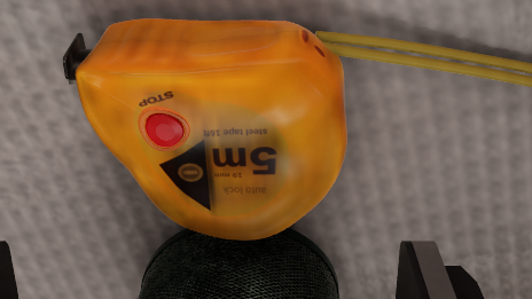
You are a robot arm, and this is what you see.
the orange tape measure at (250, 128) position wrt fingertips (mm; use signs: + is right and up and forward)	(+9, +12, +41)
the spot at (256, 49) left-right offset relative to the gripper (mm; count right as positive)	+10
TCP lateral offset to the spot at (126, 72) (mm; count right as positive)	-25
